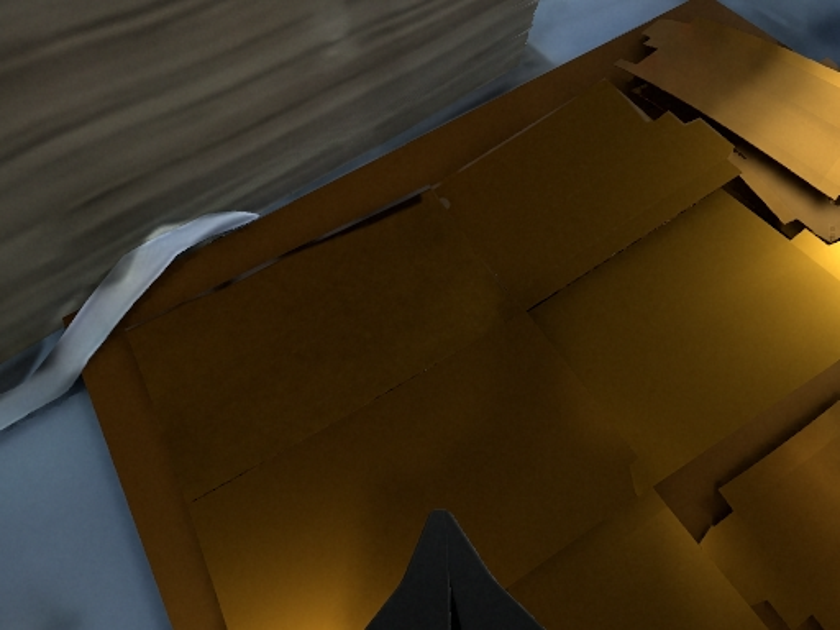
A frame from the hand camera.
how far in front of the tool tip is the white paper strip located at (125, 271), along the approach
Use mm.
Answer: 111mm
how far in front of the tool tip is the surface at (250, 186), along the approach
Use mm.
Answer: 139mm
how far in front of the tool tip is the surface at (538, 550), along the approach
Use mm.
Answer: 40mm
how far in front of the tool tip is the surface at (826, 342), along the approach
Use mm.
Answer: 73mm
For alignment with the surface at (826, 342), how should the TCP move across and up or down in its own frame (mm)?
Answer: right: 149mm, up: 21mm
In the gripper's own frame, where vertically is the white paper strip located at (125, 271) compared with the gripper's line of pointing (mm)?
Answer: up: 41mm
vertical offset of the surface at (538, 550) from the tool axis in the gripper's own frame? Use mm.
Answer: down: 45mm
